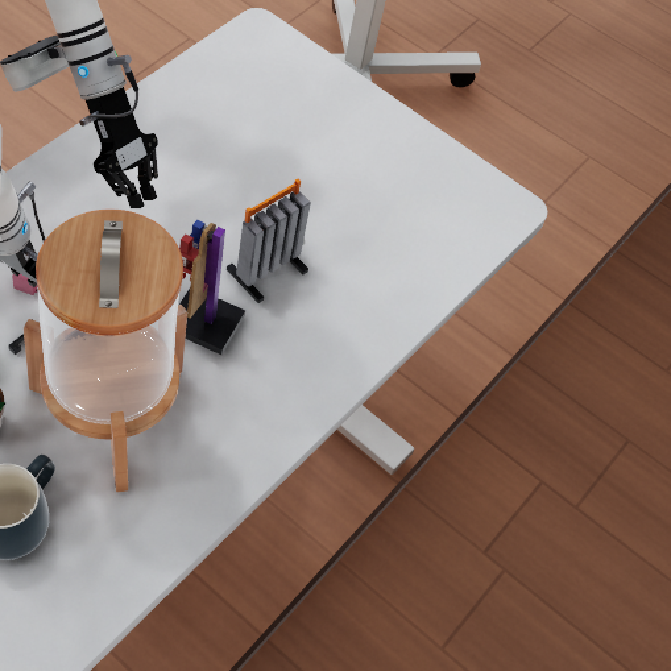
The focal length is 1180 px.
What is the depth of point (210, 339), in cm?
153.9
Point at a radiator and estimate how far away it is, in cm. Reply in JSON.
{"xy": [277, 244], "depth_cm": 155.8}
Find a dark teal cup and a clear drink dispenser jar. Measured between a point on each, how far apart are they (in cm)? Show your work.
Dark teal cup: pixel (8, 531), depth: about 129.5 cm
Clear drink dispenser jar: pixel (70, 361), depth: about 125.6 cm
Gap in the image plane: about 20.4 cm
Depth gap = 129.5 - 125.6 = 3.9 cm
Straight-line distance = sqrt(gap in the image plane^2 + depth gap^2) = sqrt(20.4^2 + 3.9^2) = 20.8 cm
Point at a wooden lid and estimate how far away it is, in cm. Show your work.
Position in the image: (125, 259)
Edge pixels: (35, 272), (182, 272)
Apparent size = 182 - 35 = 147 px
Actual size: about 15.1 cm
Depth = focal length * actual size / apparent size = 1180 * 15.1 / 147 = 121.2 cm
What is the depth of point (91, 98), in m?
1.39
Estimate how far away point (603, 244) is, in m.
2.67
